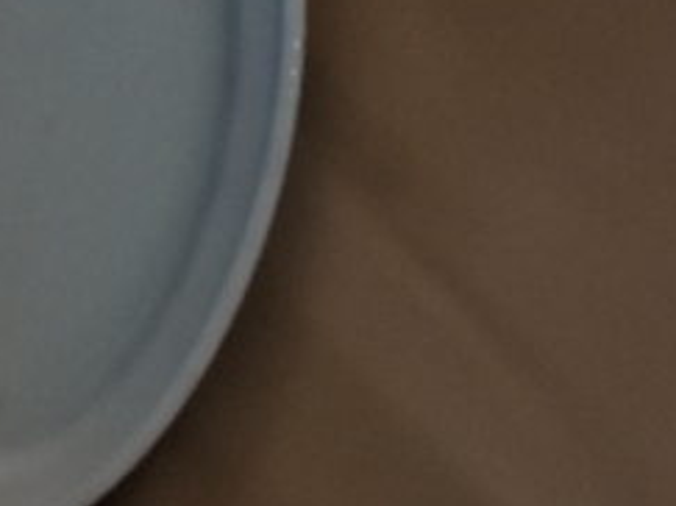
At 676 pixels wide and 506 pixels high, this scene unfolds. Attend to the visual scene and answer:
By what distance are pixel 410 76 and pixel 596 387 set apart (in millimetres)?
71

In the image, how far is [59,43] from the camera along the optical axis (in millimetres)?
355

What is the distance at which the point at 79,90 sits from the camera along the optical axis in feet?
1.145

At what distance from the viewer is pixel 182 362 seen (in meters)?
0.306

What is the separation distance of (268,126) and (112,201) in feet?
0.140

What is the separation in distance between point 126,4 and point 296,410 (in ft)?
0.310

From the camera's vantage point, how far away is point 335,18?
33.3 centimetres

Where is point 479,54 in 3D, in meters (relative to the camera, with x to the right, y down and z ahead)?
(0.026, -0.037, 0.316)

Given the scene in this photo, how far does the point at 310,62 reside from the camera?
33.3cm

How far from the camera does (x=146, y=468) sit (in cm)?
32.5

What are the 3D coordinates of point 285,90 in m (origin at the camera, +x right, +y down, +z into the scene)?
(-0.010, -0.030, 0.311)

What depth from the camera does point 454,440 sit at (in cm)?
29.8

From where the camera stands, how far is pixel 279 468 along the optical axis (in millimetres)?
312

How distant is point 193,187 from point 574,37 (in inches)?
3.07

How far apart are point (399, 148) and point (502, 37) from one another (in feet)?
0.091

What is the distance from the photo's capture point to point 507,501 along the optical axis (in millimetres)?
291

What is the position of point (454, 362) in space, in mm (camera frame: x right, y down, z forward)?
(21, 19, 302)
